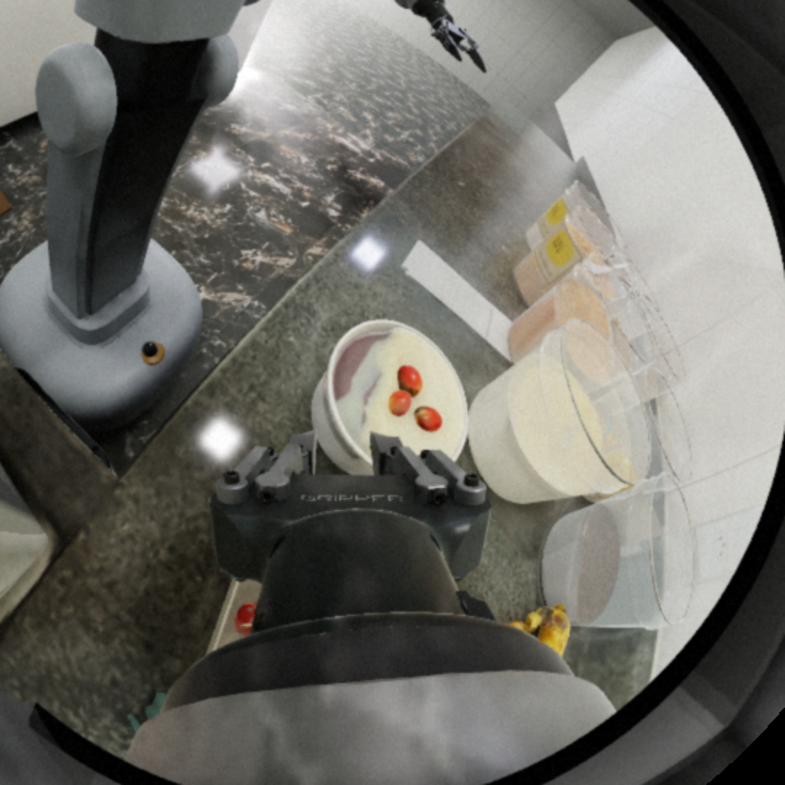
1. Say whether the white paper strip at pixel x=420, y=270 is less than 80 cm from the pincer tips. Yes or no?
yes
2. is the spot at pixel x=191, y=472 more right than the gripper fingers
Yes or no?
no
3. Looking at the image, how far left or right of the fingertips is the spot at pixel x=147, y=54 in cm? No need to be exact. Count right as positive.
-21
